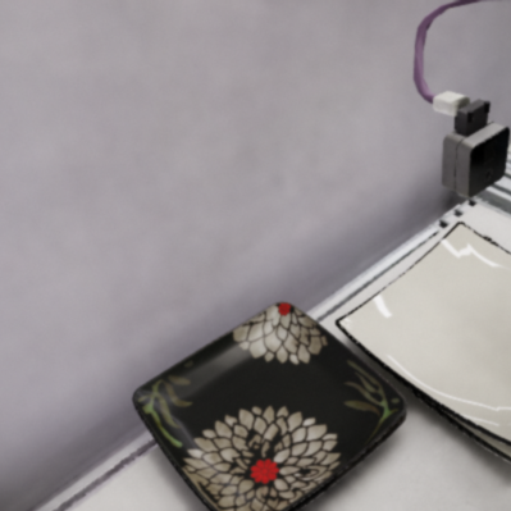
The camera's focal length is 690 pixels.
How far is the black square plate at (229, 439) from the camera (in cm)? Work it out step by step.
Actual size ≈ 19.5 cm
Opposite edges: (180, 472), (351, 350)
Size in the image = sqrt((351 - 180)^2 + (472 - 350)^2) = 210 px
Depth = focal length * actual size / size in the image = 690 * 19.5 / 210 = 64.1 cm
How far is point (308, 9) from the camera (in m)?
0.64
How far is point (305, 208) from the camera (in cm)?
76.7
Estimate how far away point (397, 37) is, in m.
0.74
